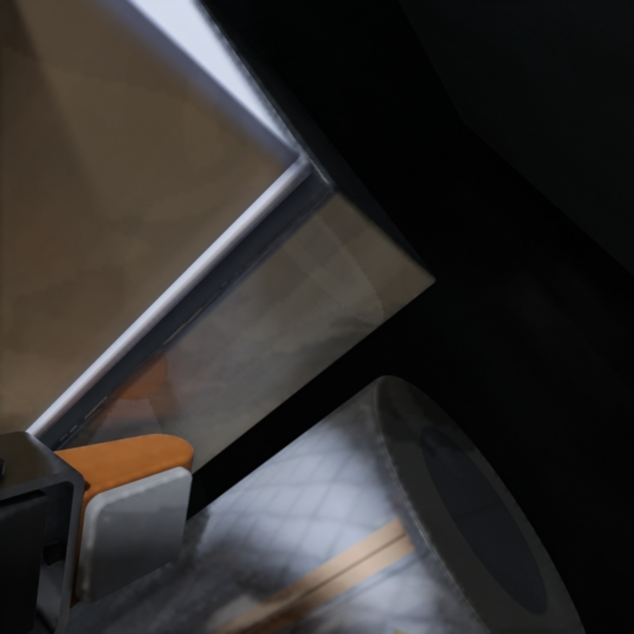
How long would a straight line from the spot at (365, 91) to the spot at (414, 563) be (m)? 0.212 metres.
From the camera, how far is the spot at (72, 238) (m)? 0.073 metres.
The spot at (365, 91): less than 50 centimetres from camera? Yes.
